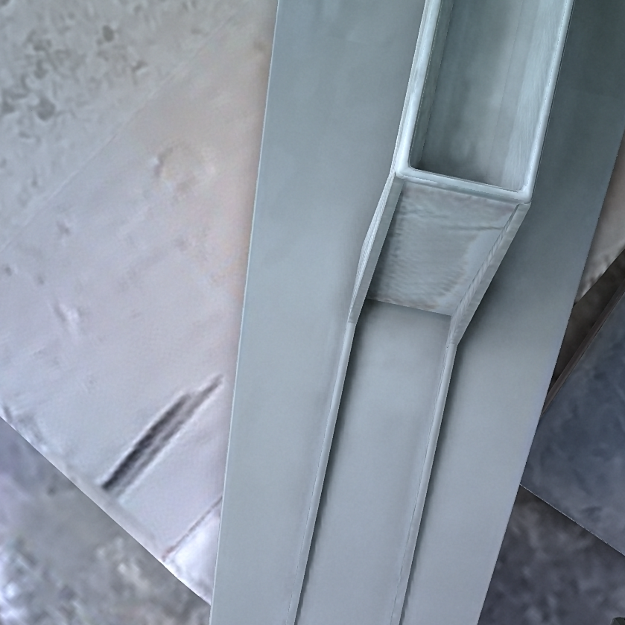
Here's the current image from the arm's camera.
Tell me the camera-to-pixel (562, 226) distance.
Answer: 22.7 cm
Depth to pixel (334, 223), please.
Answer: 22.5 cm
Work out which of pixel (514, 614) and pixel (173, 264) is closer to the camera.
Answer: Pixel (173, 264)
